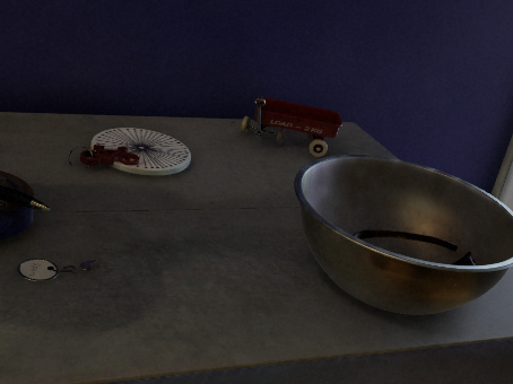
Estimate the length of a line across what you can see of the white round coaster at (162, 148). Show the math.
True span ≈ 10.2 cm
Edges: (91, 143), (190, 160)
Span in pixels = sqrt((190 - 91)^2 + (160 - 143)^2) = 100 px
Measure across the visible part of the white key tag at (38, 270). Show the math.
True span ≈ 4.3 cm
Edges: (17, 270), (74, 270)
Span in pixels = 74 - 17 = 57 px
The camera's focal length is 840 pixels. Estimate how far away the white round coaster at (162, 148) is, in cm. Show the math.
Depth = focal length * true span / span in pixels = 840 * 10.2 / 100 = 85.7 cm
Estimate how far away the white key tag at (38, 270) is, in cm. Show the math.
Depth = focal length * true span / span in pixels = 840 * 4.3 / 57 = 63.4 cm
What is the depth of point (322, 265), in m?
0.684
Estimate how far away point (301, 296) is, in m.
0.685
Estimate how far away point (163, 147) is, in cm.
88.5
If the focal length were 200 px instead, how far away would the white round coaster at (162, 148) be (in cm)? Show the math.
Depth = focal length * true span / span in pixels = 200 * 10.2 / 100 = 20.4 cm
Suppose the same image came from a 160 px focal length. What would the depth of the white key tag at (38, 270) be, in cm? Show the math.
Depth = focal length * true span / span in pixels = 160 * 4.3 / 57 = 12.1 cm
